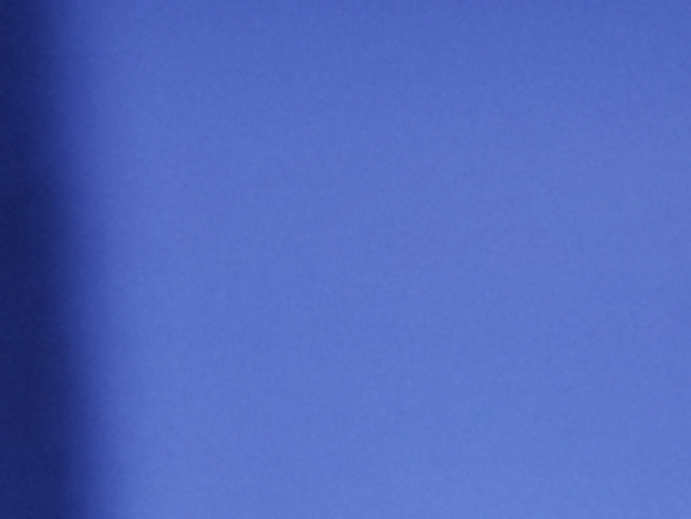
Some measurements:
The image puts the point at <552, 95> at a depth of 29 mm.
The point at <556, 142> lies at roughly 29 mm from the camera.
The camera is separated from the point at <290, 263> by 31 mm.
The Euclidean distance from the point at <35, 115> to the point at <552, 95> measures 14 mm.
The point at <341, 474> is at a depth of 38 mm.
